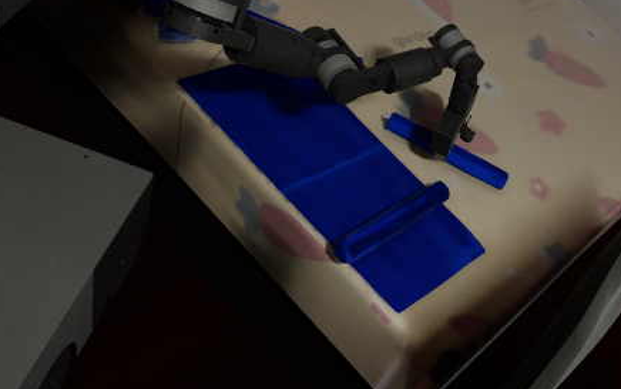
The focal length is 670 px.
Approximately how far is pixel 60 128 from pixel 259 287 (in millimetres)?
800

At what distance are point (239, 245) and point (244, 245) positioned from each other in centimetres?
6.3

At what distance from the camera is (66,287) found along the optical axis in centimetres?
145.9

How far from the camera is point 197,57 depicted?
5.243ft

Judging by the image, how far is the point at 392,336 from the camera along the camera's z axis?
131.7 cm

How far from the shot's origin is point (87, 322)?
5.311ft

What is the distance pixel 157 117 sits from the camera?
1646 mm

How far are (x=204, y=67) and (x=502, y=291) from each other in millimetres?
820

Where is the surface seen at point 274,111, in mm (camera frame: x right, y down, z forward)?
(-69, -182, 1545)

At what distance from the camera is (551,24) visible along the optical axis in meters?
2.12

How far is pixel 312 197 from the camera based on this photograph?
1421mm

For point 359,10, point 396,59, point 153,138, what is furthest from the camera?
point 359,10

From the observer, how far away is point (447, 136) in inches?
54.52

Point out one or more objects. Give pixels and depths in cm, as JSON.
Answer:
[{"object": "rolled blue towel", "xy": [382, 227], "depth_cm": 135.7}]

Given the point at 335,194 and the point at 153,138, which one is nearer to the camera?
the point at 335,194

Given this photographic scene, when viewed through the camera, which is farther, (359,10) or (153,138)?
(359,10)

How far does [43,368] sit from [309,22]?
0.99 metres

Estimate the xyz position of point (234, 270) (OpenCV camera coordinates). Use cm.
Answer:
(-17.4, 18.8, 174.5)
